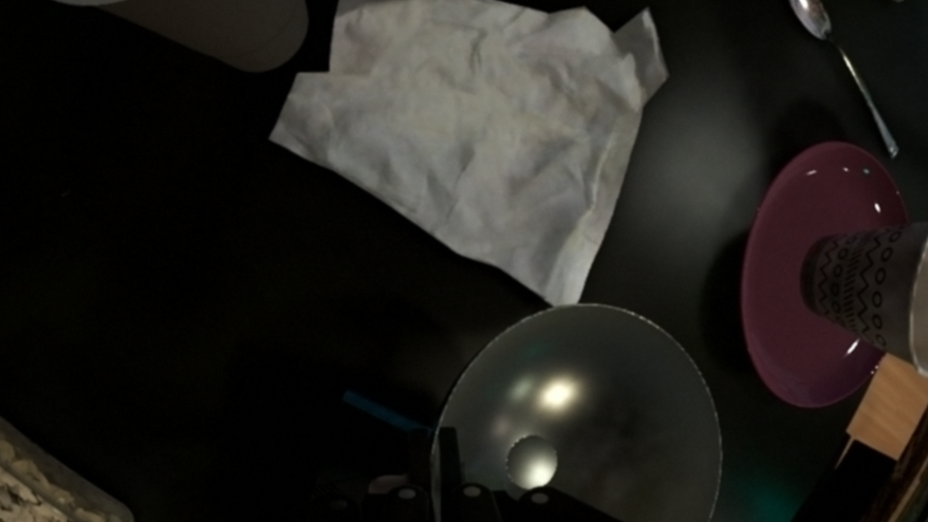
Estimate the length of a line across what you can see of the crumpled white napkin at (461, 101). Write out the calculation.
Real size ≈ 18.4 cm
Edge pixels: (331, 49), (626, 167)
Size in the image = √((626 − 331)² + (167 − 49)²) = 318 px
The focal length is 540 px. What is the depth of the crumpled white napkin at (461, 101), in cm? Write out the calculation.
Distance = focal length × real size ÷ size in the image = 540 × 18.4 ÷ 318 = 31.2 cm
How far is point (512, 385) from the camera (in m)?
0.219
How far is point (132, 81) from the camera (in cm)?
30.0
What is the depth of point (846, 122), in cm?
30.8
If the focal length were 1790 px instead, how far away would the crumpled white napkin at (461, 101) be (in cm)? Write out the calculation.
Distance = focal length × real size ÷ size in the image = 1790 × 18.4 ÷ 318 = 103.6 cm
